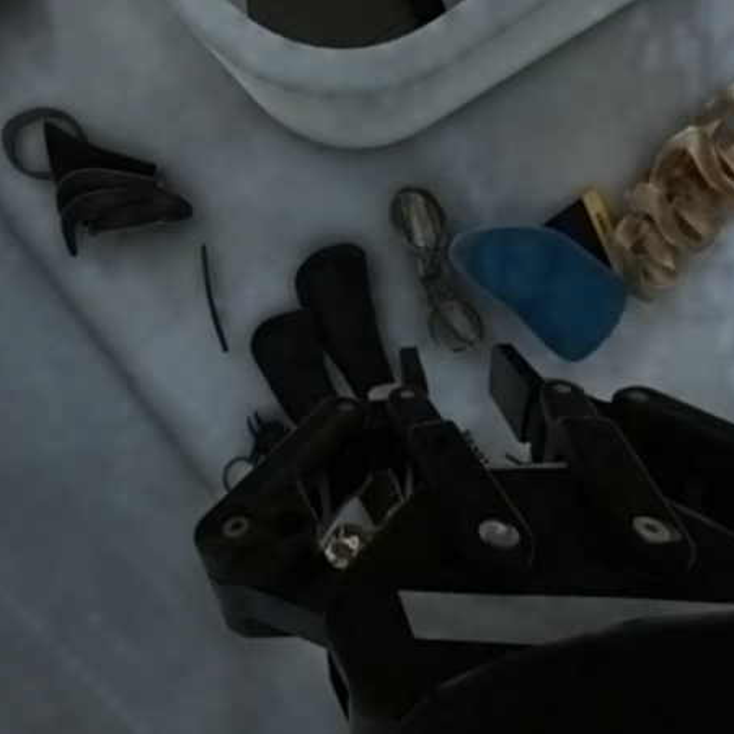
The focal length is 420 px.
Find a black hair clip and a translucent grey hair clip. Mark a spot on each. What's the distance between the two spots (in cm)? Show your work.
Black hair clip: pixel (64, 163), depth ≈ 17.7 cm
Translucent grey hair clip: pixel (415, 201), depth ≈ 18.2 cm
Offset in the image plane ≈ 15.1 cm
Depth offset = 18.2 − 17.7 = 0.5 cm
Total distance = √(offset in the image plane² + depth offset²) = √(15.1² + 0.5²) = 15.1 cm
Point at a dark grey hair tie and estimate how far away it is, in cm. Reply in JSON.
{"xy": [12, 132], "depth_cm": 18.1}
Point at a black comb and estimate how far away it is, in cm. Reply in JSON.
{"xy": [289, 361], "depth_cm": 20.4}
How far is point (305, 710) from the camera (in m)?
0.225
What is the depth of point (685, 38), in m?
0.163
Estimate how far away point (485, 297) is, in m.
0.198
